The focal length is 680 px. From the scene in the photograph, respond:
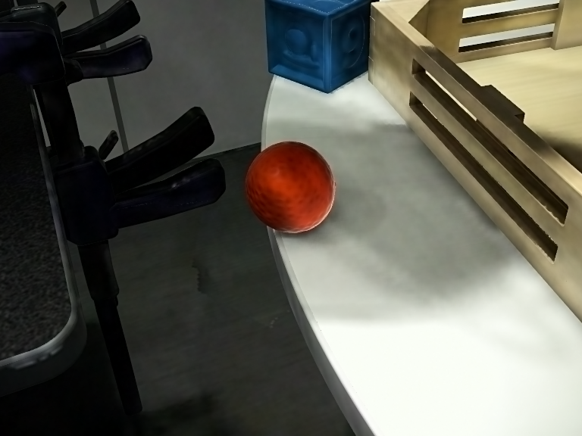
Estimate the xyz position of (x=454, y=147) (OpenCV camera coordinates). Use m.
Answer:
(0.087, -0.038, 0.366)

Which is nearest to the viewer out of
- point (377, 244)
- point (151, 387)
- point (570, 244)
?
point (570, 244)

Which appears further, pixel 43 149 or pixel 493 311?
pixel 43 149

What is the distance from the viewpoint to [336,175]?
1.218 feet

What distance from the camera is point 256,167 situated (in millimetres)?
312

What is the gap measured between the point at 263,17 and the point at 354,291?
55.10 inches

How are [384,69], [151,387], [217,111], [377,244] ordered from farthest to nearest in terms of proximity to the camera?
[217,111] → [151,387] → [384,69] → [377,244]

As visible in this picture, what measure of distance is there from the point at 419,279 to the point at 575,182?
77mm

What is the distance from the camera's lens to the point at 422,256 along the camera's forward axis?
317mm

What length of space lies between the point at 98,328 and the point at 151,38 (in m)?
0.65

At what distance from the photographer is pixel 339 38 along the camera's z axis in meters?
0.43

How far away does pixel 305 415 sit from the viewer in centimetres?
112.9

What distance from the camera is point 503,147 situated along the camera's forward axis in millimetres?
328

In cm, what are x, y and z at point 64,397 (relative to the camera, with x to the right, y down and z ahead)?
(-39.1, 31.0, 117.5)

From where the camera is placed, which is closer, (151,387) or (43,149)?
(43,149)

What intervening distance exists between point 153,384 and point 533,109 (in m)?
0.94

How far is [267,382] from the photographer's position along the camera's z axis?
1186 millimetres

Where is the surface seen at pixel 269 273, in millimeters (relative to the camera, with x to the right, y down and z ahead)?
(-44, 115, 1407)

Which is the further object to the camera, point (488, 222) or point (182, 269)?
point (182, 269)

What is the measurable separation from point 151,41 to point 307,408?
0.88 m

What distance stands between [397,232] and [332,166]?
2.59 inches

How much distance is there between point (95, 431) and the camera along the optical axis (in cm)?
111.8

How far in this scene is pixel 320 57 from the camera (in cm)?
43.8
